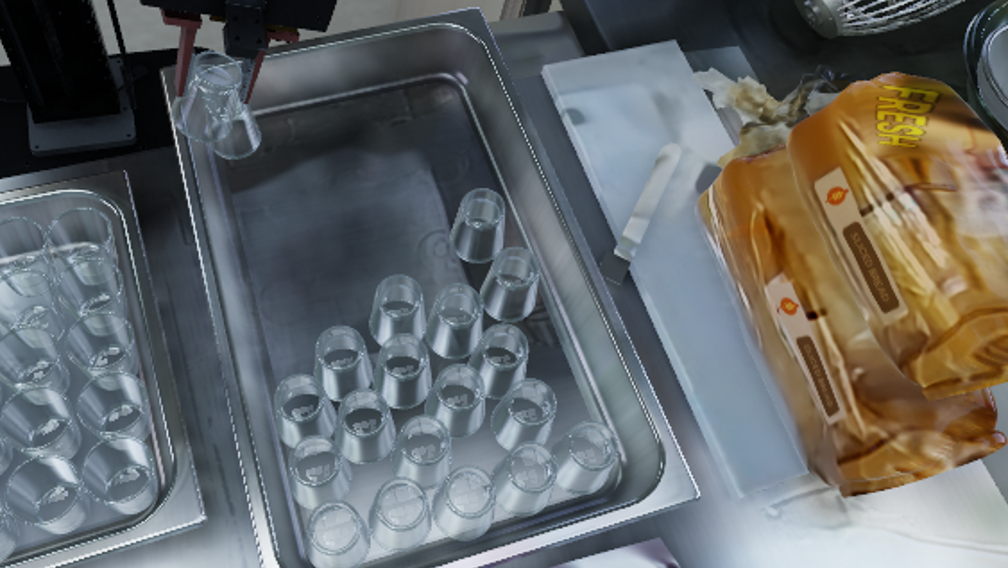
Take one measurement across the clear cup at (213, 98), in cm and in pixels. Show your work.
Actual size ≈ 4.3 cm
Endpoints: (188, 86), (236, 110)
Size in pixels = sqrt((236 - 188)^2 + (110 - 86)^2) = 54 px
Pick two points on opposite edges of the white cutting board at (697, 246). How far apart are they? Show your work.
Actual size ≈ 50.1 cm
Endpoints: (611, 52), (800, 474)
Size in pixels = sqrt((800 - 611)^2 + (474 - 52)^2) = 462 px
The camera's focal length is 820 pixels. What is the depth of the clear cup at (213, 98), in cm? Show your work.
Distance from the camera = focal length * actual size / size in pixels = 820 * 4.3 / 54 = 65.3 cm
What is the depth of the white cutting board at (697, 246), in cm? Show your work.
Distance from the camera = focal length * actual size / size in pixels = 820 * 50.1 / 462 = 88.9 cm
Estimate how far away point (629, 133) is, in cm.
89.7
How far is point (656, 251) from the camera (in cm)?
82.4
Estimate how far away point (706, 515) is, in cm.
71.1
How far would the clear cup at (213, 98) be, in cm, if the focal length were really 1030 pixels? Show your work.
Distance from the camera = focal length * actual size / size in pixels = 1030 * 4.3 / 54 = 82.0 cm
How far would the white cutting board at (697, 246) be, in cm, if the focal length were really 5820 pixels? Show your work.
Distance from the camera = focal length * actual size / size in pixels = 5820 * 50.1 / 462 = 631.1 cm
